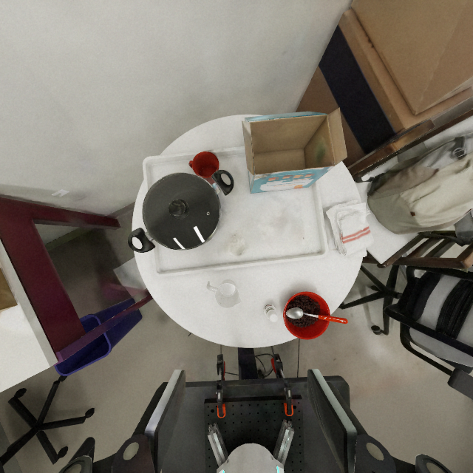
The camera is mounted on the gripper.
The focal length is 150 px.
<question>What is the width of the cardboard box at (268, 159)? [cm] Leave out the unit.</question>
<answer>27.5</answer>
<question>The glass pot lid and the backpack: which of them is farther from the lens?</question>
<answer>backpack</answer>
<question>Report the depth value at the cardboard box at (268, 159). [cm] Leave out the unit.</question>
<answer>59.8</answer>
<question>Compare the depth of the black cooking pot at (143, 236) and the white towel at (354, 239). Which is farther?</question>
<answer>white towel</answer>
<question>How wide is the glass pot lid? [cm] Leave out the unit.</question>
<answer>24.5</answer>
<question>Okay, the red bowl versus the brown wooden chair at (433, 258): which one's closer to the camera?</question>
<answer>red bowl</answer>
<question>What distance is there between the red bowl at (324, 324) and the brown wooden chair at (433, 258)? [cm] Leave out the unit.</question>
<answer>56.4</answer>
